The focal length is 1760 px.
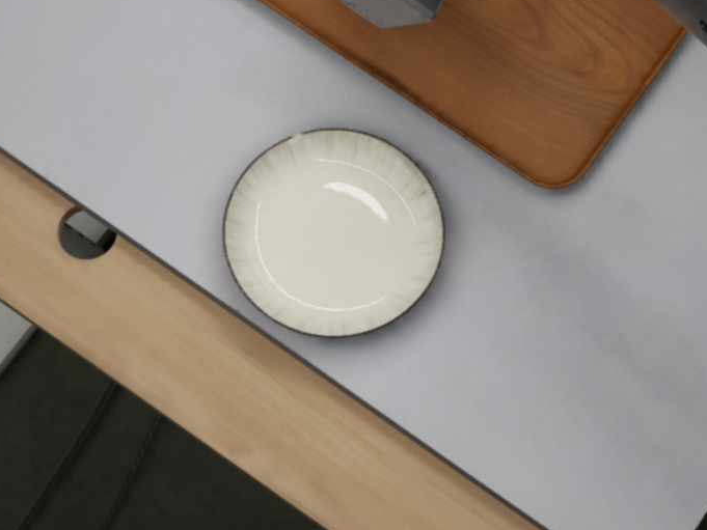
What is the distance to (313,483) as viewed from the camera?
4.694 feet

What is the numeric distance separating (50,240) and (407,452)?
1.148ft

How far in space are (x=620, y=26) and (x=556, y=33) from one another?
56mm

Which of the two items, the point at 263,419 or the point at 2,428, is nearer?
the point at 263,419

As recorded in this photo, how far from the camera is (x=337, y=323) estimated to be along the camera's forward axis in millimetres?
1439

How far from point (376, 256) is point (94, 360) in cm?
24.8

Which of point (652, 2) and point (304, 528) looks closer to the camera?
point (652, 2)

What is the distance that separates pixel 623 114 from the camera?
1.49 meters

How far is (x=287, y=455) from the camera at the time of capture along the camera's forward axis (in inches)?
56.58

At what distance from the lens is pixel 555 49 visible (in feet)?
5.00

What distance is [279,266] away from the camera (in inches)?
57.37

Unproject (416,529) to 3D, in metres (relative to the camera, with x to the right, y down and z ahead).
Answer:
(0.051, 0.213, 1.421)

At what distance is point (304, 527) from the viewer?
2051 mm

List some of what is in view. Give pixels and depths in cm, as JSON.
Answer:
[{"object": "white plate", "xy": [295, 232], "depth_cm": 146.5}]

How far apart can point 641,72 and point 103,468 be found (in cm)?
86.9

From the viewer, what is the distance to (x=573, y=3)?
153.9cm

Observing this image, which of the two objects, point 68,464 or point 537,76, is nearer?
point 537,76

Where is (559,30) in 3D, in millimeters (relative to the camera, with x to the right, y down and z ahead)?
(178, -204, 1531)
